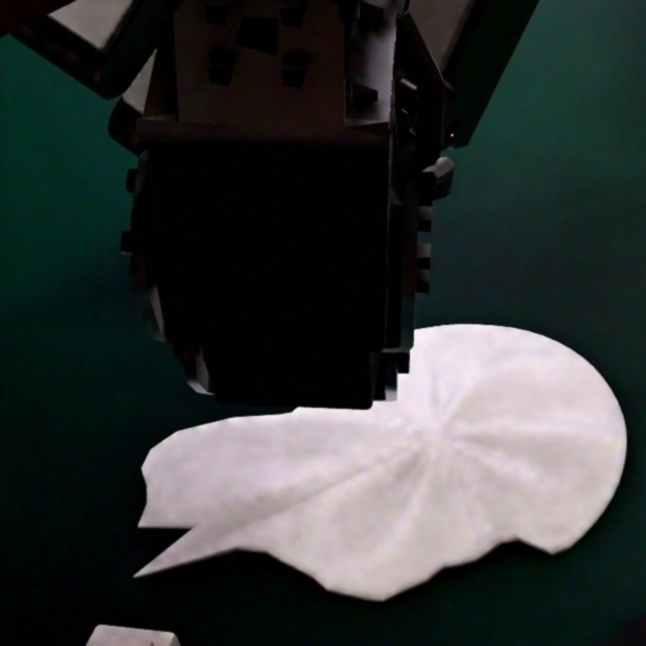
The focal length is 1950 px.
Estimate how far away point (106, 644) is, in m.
0.386
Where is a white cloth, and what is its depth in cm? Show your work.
Position in the image: (505, 448)
Edges: (166, 528), (619, 406)
Span in the image = √((619 − 166)² + (528 − 406)²) = 469 px
Actual span ≈ 10.0 cm
Distance = focal length × actual span ÷ span in the image = 1950 × 10.0 ÷ 469 = 41.6 cm
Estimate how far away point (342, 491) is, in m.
0.408
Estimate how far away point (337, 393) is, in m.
0.335
